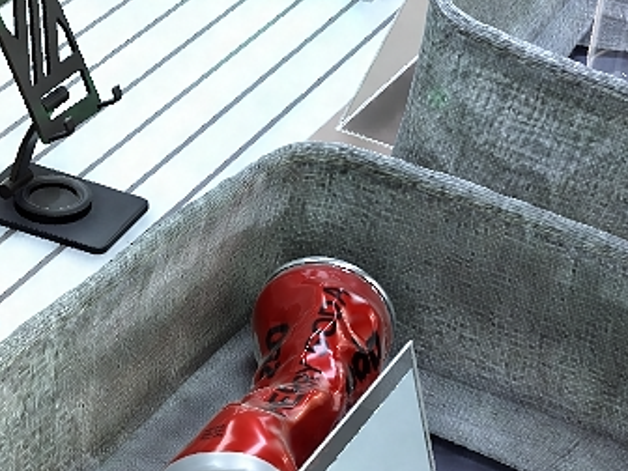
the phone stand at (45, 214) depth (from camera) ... 1.098 m
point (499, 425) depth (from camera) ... 0.744 m
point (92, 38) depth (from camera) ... 1.295 m
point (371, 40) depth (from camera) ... 1.329 m
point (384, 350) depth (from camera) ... 0.728 m
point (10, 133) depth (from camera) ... 1.187 m
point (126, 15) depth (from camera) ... 1.325 m
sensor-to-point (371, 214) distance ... 0.756 m
